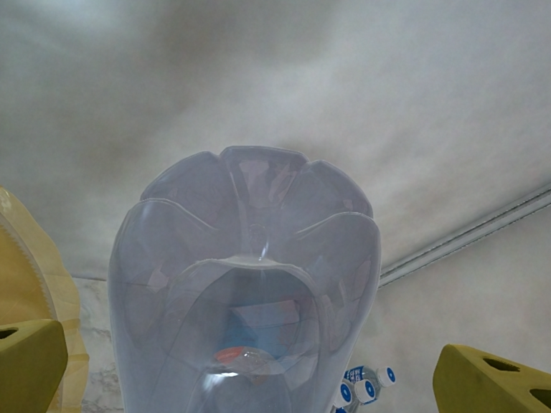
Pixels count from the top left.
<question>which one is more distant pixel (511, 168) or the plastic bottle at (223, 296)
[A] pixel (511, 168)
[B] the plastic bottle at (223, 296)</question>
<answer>A</answer>
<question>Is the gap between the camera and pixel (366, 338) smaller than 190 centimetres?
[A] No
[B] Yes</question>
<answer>B</answer>
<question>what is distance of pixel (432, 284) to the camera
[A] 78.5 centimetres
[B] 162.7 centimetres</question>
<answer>A</answer>
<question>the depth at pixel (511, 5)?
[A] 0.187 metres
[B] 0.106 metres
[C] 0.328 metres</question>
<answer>C</answer>
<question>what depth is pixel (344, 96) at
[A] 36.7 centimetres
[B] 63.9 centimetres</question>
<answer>A</answer>
